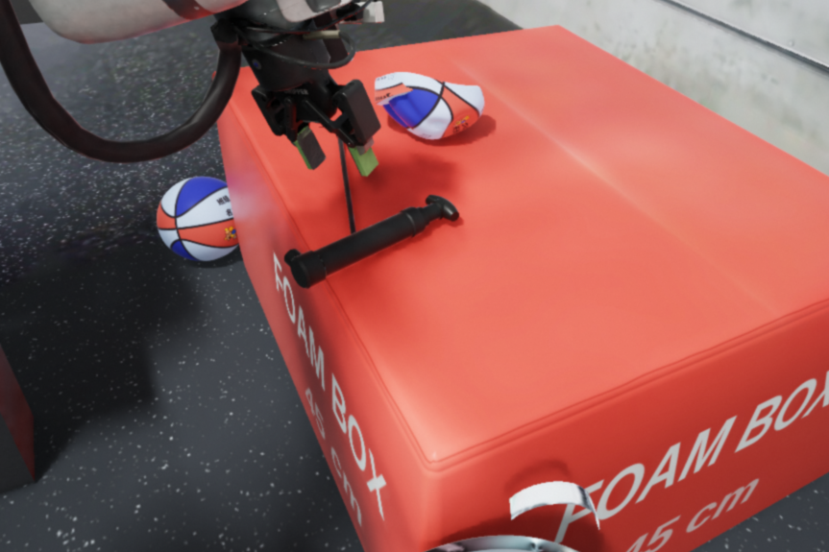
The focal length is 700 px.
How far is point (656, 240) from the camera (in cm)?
86.9
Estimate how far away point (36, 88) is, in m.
0.541
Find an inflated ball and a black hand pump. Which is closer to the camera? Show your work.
Inflated ball: pixel (194, 228), depth ~ 137.3 cm
Black hand pump: pixel (346, 254), depth ~ 76.8 cm
Comparison: 76.8 < 137.3
Closer: black hand pump
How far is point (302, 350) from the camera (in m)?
1.004
